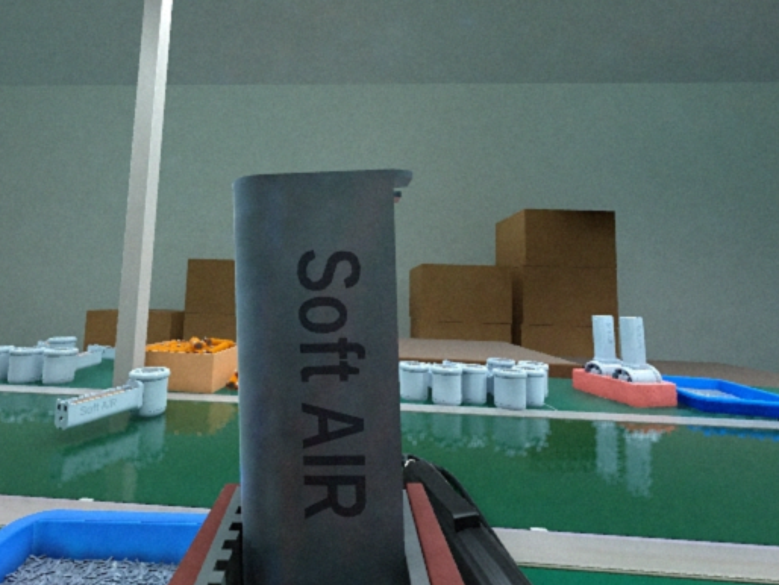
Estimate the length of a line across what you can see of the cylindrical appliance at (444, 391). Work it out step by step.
Physical size ~ 7.1 cm
Edges: (444, 365), (444, 406)
Size in the image = 406 - 365 = 41 px
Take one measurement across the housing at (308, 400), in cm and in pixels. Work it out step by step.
Physical size ~ 2.9 cm
Edges: (237, 400), (399, 400)
Size in the image = 399 - 237 = 162 px
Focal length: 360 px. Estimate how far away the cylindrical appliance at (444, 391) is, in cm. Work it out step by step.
Depth = focal length * physical size / size in the image = 360 * 7.1 / 41 = 62.3 cm
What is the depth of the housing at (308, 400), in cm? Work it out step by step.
Depth = focal length * physical size / size in the image = 360 * 2.9 / 162 = 6.4 cm
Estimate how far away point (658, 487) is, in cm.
37.2
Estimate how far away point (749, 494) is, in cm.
36.2
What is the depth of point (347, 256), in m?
0.062
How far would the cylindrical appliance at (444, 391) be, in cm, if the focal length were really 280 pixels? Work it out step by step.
Depth = focal length * physical size / size in the image = 280 * 7.1 / 41 = 48.5 cm
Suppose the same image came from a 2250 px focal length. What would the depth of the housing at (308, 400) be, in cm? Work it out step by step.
Depth = focal length * physical size / size in the image = 2250 * 2.9 / 162 = 40.3 cm
